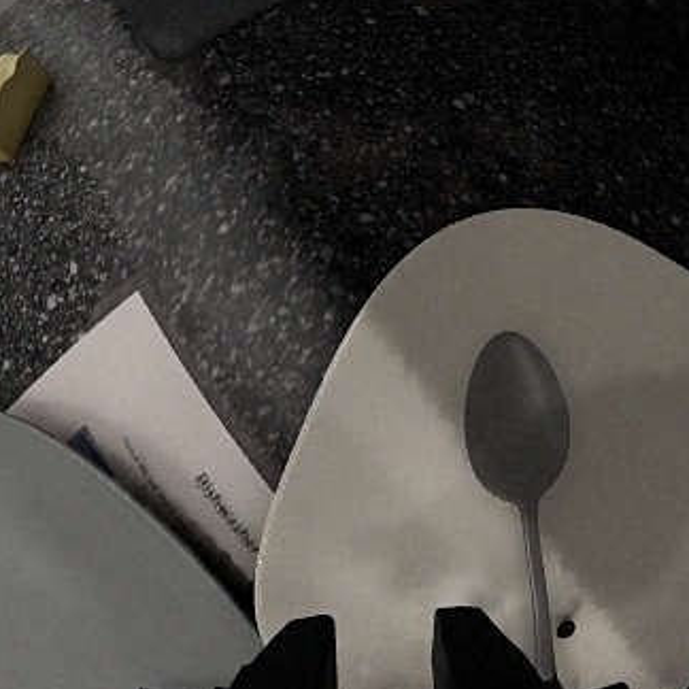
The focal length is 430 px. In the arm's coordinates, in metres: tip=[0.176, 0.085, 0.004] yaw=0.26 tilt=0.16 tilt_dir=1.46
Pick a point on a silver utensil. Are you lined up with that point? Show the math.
Silver utensil: at (498, 422)
Going straight down, the gripper lands at: (376, 587)
Error right in the image: about 0.041 m
Error up in the image: about 0.055 m
Image right, in the arm's axes = (cos(yaw), sin(yaw)) = (cos(0.26), sin(0.26)) = (0.966, 0.257)
Image up, in the arm's axes = (-sin(yaw), cos(yaw)) = (-0.257, 0.966)
Move = error right * image right + error up * image up = 0.041 * (0.966, 0.257) + 0.055 * (-0.257, 0.966) = (0.025, 0.064) m
New position = tip + move = (0.176, 0.085) + (0.025, 0.064) = (0.201, 0.149) m
Distance to move = sqrt(0.025^2 + 0.064^2) = 0.069 m
Lined up (within 0.02 m)? 0.069 >= 0.02, so no
